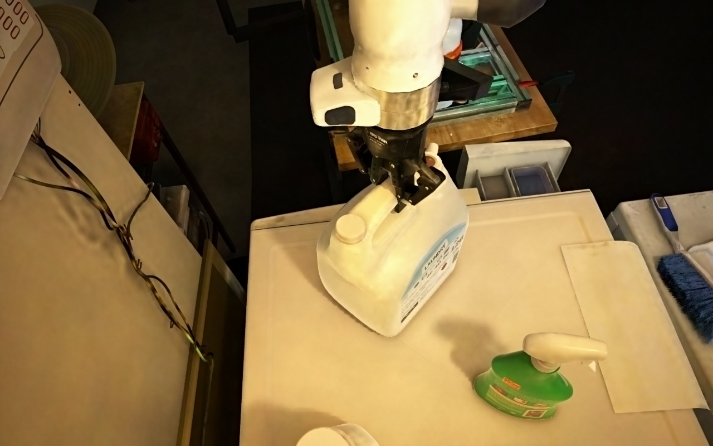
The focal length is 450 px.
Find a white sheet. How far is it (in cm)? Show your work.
Location: (609, 299)
Edges: (606, 241), (661, 410)
Apparent span = sqrt((661 - 606)^2 + (410 - 241)^2) = 178 px
Physical span: about 28.4 cm
Distance = focal length * physical span / apparent span = 450 * 28.4 / 178 = 71.8 cm
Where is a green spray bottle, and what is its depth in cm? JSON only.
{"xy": [530, 396], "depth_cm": 59.6}
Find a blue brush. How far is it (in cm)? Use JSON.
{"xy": [686, 276], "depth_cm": 83.5}
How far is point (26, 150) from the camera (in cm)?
48.0
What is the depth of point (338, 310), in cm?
79.9
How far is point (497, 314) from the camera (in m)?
0.773
